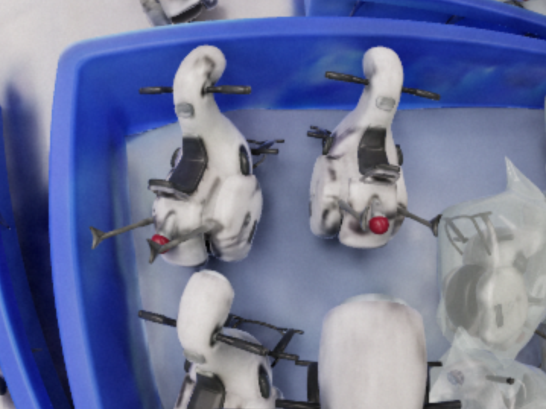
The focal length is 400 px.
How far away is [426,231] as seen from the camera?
0.30 m

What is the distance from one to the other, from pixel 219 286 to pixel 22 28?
0.34 metres

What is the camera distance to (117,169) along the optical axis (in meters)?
0.27

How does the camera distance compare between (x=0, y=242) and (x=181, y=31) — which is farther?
(x=181, y=31)

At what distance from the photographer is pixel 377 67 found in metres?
0.22

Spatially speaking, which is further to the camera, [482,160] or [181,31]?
[482,160]

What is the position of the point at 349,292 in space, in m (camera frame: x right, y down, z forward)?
(0.054, 0.064, 0.281)

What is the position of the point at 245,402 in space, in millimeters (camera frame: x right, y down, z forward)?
(-18, 109, 204)

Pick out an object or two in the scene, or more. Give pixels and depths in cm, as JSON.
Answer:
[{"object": "white toy motorbike", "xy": [225, 380], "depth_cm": 19.9}, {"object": "bagged toy motorbike", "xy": [510, 292], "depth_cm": 21.8}]

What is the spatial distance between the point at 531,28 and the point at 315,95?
20.6 cm

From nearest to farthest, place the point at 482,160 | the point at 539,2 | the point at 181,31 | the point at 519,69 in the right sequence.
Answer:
the point at 181,31, the point at 519,69, the point at 482,160, the point at 539,2

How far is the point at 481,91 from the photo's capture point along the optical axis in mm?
316

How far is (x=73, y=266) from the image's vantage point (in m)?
0.19

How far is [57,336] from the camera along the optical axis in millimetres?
258

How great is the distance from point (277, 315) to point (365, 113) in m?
0.15

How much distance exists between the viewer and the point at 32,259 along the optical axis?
10.63 inches

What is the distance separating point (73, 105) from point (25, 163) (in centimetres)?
11.8

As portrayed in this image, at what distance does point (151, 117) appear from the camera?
0.29 metres
